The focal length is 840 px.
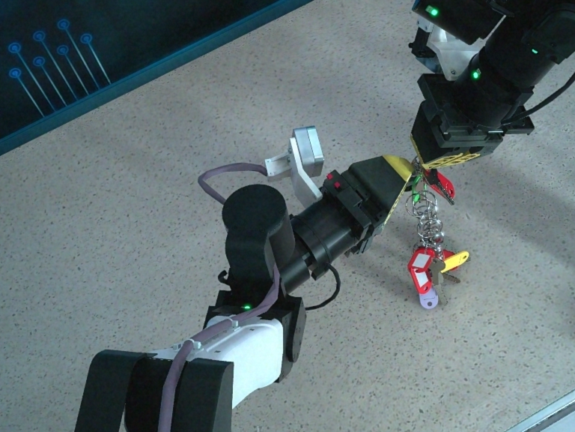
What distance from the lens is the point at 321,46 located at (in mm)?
1241

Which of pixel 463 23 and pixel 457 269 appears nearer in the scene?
pixel 463 23

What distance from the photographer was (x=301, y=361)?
3.229 feet

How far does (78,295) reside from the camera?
108.6cm

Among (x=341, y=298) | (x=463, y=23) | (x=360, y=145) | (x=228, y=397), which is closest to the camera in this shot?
(x=228, y=397)

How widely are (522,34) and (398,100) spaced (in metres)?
0.507

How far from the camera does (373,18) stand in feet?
4.112

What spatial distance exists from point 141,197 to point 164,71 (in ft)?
0.873

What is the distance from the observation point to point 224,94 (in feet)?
4.017

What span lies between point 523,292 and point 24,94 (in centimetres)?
75.7

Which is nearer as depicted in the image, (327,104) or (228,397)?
(228,397)

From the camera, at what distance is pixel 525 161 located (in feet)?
3.527

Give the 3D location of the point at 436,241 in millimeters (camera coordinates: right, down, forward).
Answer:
(183, 32, 1026)

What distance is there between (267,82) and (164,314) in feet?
1.251

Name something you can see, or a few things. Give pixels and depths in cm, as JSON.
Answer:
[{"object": "red key tag", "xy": [436, 181], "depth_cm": 83.1}]

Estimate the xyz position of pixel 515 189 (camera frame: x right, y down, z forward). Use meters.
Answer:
(0.290, -0.034, 1.056)

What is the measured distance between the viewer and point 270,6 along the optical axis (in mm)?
1328

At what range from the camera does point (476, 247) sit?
3.353 ft
